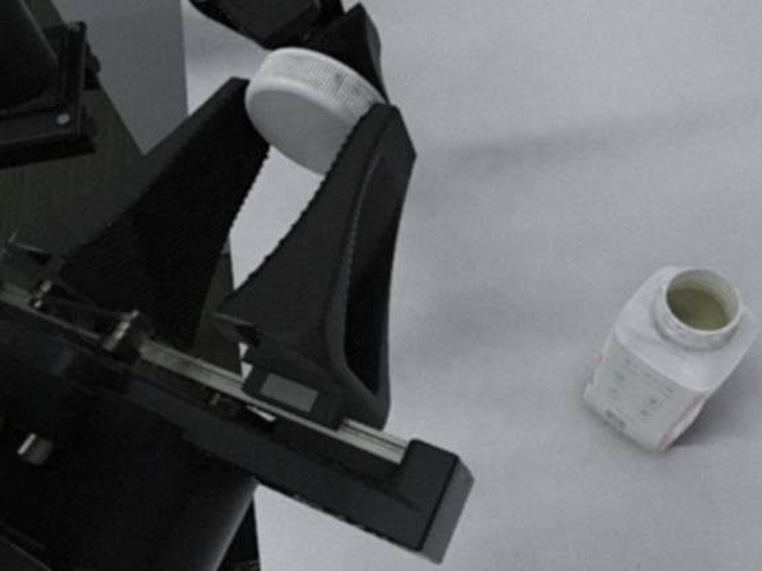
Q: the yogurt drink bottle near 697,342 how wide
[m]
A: about 0.057 m
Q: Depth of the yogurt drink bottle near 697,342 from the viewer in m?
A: about 0.333 m
